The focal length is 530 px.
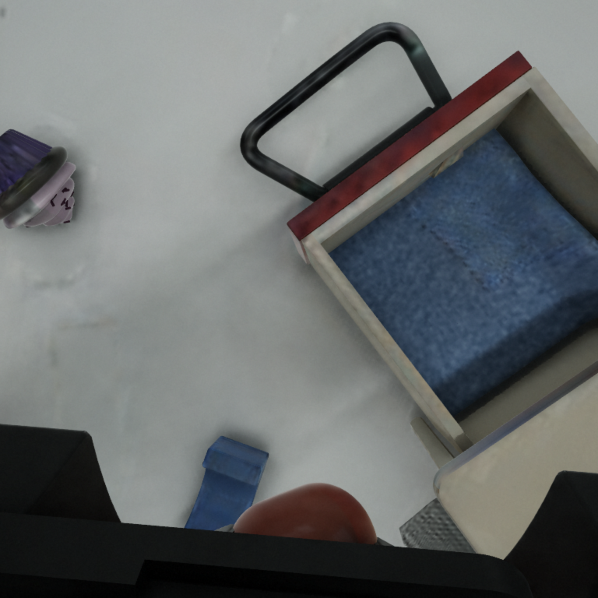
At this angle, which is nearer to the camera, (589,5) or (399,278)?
(399,278)

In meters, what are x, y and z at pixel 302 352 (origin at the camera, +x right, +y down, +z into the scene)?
(0.002, 0.030, 0.297)

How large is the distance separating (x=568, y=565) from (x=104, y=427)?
11.56 inches

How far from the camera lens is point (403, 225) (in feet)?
0.82

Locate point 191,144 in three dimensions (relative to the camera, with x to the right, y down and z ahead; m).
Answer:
(-0.062, -0.090, 0.305)

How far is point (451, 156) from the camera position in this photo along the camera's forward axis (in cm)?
22.9

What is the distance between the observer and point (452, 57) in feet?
0.97

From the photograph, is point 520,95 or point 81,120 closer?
point 520,95

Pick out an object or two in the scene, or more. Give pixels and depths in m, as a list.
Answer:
- cupcake [28, 199]: 0.270 m

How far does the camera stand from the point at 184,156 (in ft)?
1.00

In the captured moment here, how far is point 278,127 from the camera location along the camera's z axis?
0.30 meters

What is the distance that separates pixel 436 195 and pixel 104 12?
8.89 inches

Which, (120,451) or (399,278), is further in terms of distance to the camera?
(120,451)

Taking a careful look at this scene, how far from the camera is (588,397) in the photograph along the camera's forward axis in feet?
0.60

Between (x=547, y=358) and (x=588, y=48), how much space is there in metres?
0.18

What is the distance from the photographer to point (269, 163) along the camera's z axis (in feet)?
0.83

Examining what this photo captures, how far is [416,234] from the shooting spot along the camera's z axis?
0.25 metres

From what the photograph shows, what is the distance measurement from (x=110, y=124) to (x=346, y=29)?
0.483 feet
